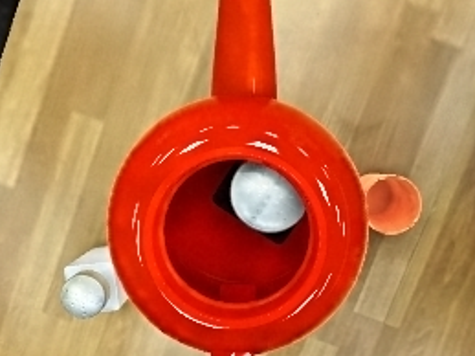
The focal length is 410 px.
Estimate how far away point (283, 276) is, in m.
0.217
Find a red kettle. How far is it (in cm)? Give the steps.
Location: (246, 311)
Edges: (108, 249), (346, 152)
Span in pixels = √((346 - 108)² + (249 - 152)²) = 257 px
Real span ≈ 9.0 cm
Distance from the camera = focal length · real span / span in pixels = 410 · 9.0 / 257 = 14.4 cm
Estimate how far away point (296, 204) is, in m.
0.148
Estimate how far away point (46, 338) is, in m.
0.340
